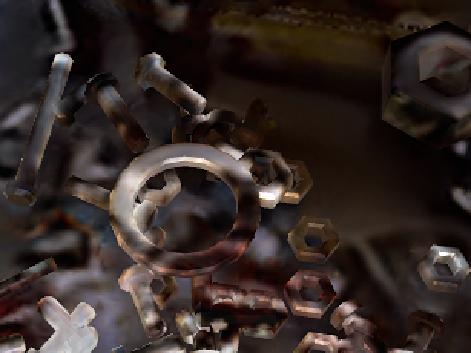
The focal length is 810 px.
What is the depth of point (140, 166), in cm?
12.3
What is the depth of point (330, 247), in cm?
12.5
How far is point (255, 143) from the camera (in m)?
0.131
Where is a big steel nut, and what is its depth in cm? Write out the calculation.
Pixel: (422, 48)
Opposite edges: (414, 137), (469, 32)
Span in the image = √((469 - 414)² + (137 - 32)²) = 119 px
True span ≈ 1.9 cm
Distance = focal length × true span / span in the image = 810 × 1.9 / 119 = 12.9 cm
